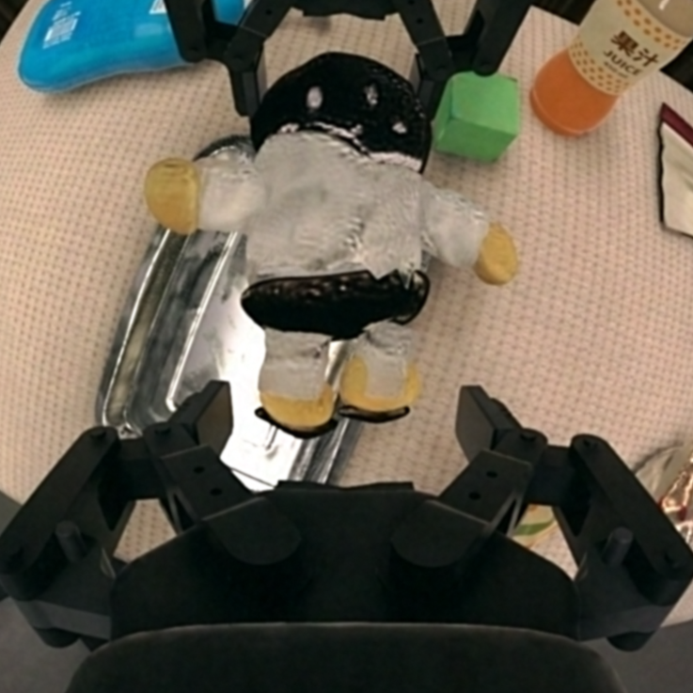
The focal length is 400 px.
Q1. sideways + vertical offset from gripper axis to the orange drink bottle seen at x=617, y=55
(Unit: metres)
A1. right: 0.171 metres, up: 0.187 metres

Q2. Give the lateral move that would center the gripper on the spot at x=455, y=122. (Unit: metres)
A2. right: 0.072 metres

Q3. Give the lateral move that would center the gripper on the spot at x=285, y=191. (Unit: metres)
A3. left: 0.022 metres

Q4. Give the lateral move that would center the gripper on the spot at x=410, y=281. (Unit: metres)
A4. right: 0.026 metres

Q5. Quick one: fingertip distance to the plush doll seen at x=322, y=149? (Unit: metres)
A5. around 0.096 metres

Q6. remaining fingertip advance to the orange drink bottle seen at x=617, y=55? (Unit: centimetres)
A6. around 7.0 centimetres

